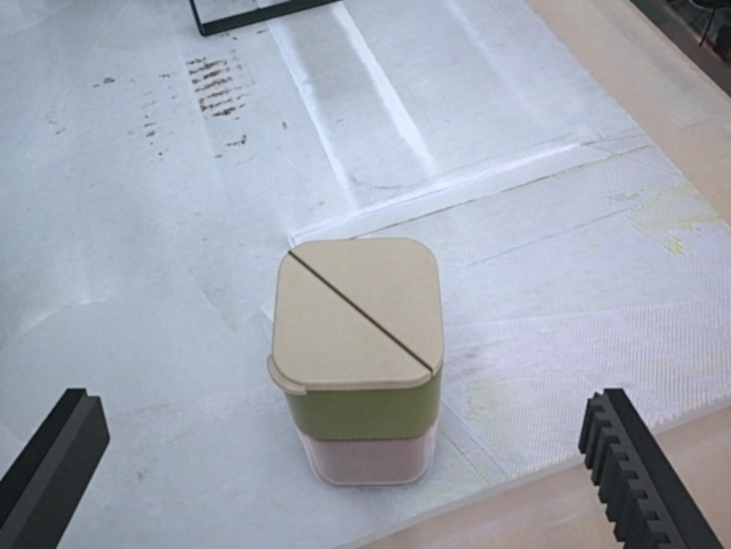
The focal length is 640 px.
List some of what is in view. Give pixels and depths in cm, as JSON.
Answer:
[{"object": "small black metal shelf", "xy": [241, 18], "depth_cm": 52.3}, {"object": "green container", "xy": [359, 361], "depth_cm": 21.1}]

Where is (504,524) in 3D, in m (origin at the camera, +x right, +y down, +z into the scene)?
(0.069, 0.124, 0.317)

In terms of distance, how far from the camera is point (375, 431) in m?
0.243

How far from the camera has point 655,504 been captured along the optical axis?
0.096m

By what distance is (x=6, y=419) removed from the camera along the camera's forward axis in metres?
0.341

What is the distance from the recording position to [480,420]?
1.075ft

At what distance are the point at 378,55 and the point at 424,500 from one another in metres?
0.336

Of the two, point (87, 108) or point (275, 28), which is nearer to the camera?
point (87, 108)

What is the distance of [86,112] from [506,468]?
0.386 meters

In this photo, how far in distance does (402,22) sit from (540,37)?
0.110m

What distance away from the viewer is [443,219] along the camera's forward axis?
0.402 meters

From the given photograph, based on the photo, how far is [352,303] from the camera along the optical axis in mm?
223

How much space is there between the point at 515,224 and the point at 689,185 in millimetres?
117

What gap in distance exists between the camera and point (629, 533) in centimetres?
9.9

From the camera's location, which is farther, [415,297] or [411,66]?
[411,66]

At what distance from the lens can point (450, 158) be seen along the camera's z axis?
0.431 meters

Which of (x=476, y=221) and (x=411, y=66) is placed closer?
(x=476, y=221)

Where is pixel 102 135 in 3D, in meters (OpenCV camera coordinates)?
(-0.190, -0.100, 0.460)
